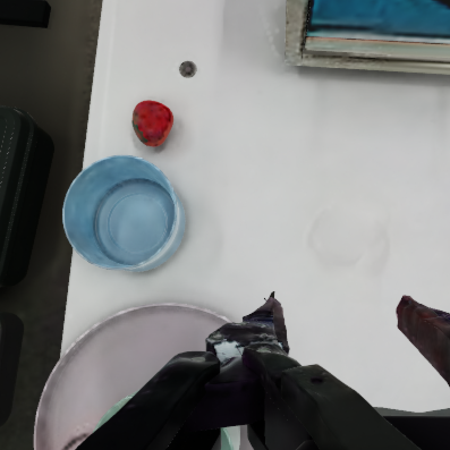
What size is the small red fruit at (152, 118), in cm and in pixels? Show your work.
Physical size: about 4.4 cm
Edges: (141, 141), (160, 103)
Size in the image = sqrt((160 - 141)^2 + (141 - 103)^2) = 42 px
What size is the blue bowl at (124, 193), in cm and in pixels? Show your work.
Physical size: about 11.9 cm
Edges: (62, 213), (184, 213)
Size in the image = 184 - 62 = 122 px
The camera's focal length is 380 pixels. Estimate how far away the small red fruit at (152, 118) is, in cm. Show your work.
Depth = focal length * physical size / size in the image = 380 * 4.4 / 42 = 39.8 cm
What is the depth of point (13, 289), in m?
1.020
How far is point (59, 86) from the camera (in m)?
1.064
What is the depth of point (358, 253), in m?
0.407
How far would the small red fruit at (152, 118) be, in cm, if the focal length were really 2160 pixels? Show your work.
Depth = focal length * physical size / size in the image = 2160 * 4.4 / 42 = 226.3 cm
